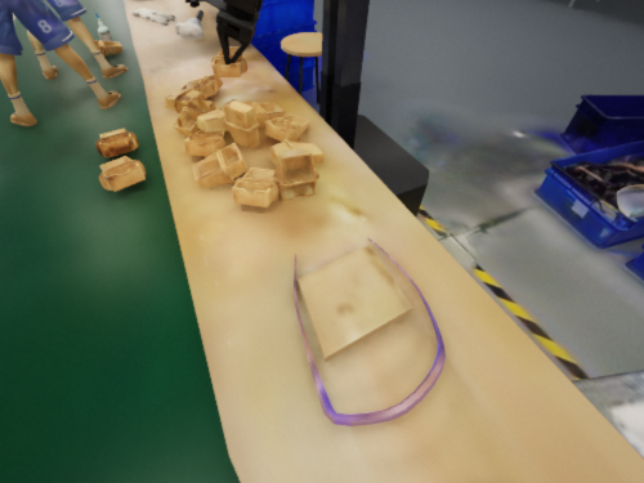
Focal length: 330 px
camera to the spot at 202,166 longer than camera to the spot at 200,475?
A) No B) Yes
B
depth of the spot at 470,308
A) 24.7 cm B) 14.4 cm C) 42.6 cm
C
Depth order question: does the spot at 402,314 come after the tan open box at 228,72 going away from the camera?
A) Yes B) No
B
